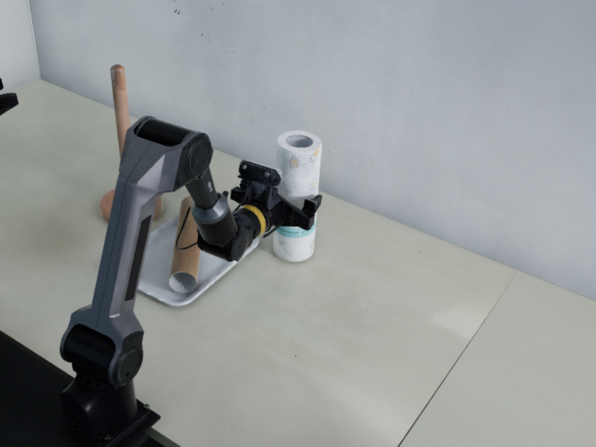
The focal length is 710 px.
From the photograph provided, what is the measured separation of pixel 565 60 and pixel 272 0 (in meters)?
0.592

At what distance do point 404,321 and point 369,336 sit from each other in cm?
7.8

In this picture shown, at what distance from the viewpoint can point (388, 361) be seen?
46.36 inches

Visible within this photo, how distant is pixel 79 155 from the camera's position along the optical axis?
167.4 centimetres

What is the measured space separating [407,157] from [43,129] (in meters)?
0.927

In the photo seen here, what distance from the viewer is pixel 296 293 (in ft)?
4.284

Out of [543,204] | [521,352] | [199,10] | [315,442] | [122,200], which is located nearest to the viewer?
[122,200]

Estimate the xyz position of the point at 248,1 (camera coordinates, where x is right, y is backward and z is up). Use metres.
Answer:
(-0.102, -1.475, 0.462)

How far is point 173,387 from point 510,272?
2.274ft

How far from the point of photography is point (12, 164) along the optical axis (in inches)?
64.04

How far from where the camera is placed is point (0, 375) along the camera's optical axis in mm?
1074

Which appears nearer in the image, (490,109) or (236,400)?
(236,400)

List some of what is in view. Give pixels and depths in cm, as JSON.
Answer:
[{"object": "paper towel holder", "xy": [118, 71], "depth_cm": 131.0}]

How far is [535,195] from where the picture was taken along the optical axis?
4.284 feet

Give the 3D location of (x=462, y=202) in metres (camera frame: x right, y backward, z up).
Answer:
(0.324, -1.402, 0.041)

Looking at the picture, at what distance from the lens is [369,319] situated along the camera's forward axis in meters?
1.259

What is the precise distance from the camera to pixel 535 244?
1.352 metres

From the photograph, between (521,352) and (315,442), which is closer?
(315,442)
